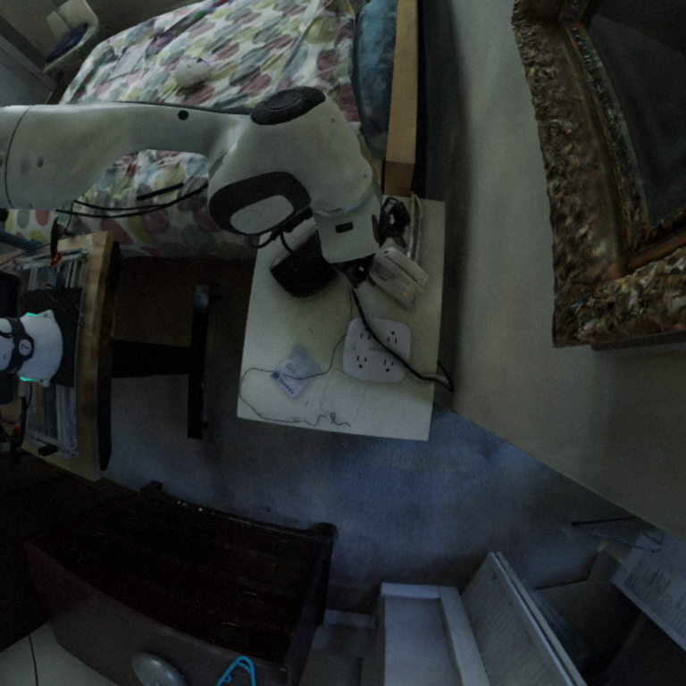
What's the z-distance of the flat square packet @ <292, 364> from the camera? Give it in cm.
Answer: 59.8 cm
distance from the white power strip @ <359, 347> to the flat square packet @ <292, 364>? Give it in cm.
Answer: 13.0 cm
For the log: distance between the spot at <642, 134> and the spot at <250, 598>? Give it in cm.
Answer: 110.2 cm
Is the white power strip @ <359, 347> nearer to the camera than the dresser drawer @ <193, 554>, or the other way round?
Answer: The white power strip
Tell me how far it is between the dresser drawer @ <193, 554> and the spot at <573, 374>. Give it in cm.
Answer: 114.0 cm
I want to know how far the spot at <642, 134> is from the camera. Give it in cm.
Answer: 10.1 cm
